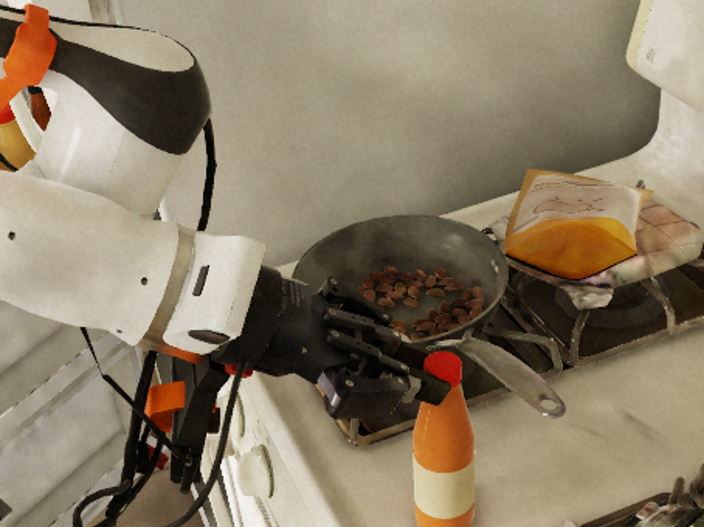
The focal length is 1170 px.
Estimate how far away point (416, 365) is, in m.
0.88
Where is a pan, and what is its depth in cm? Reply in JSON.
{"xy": [442, 251], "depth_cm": 118.3}
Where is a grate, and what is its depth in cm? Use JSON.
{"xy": [535, 324], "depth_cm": 114.3}
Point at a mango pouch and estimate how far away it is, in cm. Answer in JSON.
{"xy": [583, 217], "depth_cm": 111.1}
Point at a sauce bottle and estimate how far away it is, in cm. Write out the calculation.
Location: (450, 510)
Opposite edges: (412, 444), (474, 444)
Apparent size = 474 - 412 = 62 px
Actual size ~ 4.7 cm
Distance = focal length * actual size / apparent size = 1170 * 4.7 / 62 = 88.7 cm
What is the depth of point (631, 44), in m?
1.30
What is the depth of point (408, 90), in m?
1.26
